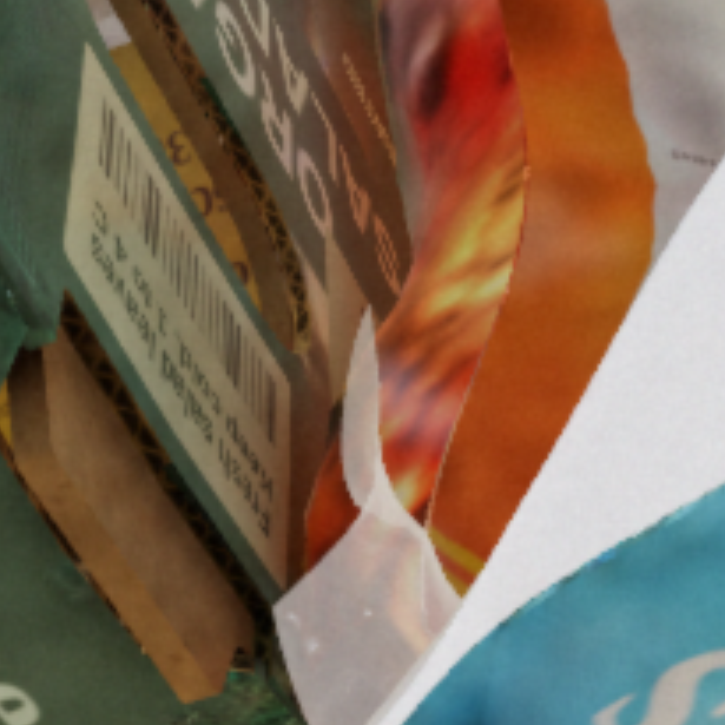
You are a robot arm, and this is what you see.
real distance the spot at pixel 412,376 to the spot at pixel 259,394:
3 cm
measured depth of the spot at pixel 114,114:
34 cm
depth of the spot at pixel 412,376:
35 cm
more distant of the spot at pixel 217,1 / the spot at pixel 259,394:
The spot at pixel 217,1
